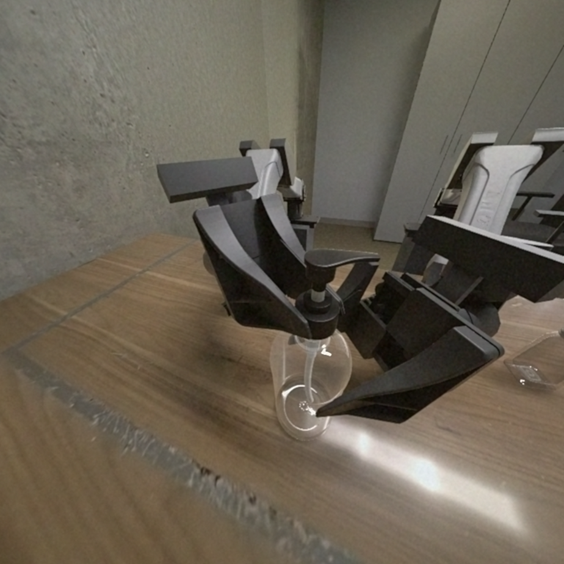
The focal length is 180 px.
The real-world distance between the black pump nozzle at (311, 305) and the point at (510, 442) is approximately 0.296m.
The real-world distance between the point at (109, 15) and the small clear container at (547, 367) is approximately 1.189m.
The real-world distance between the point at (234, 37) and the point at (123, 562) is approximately 1.622m.
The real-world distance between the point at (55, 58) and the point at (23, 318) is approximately 0.616m.
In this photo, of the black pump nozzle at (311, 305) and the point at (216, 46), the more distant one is the point at (216, 46).
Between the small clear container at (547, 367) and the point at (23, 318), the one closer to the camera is the small clear container at (547, 367).
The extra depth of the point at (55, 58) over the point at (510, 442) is 0.240m.
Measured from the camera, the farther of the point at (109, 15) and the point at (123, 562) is the point at (109, 15).
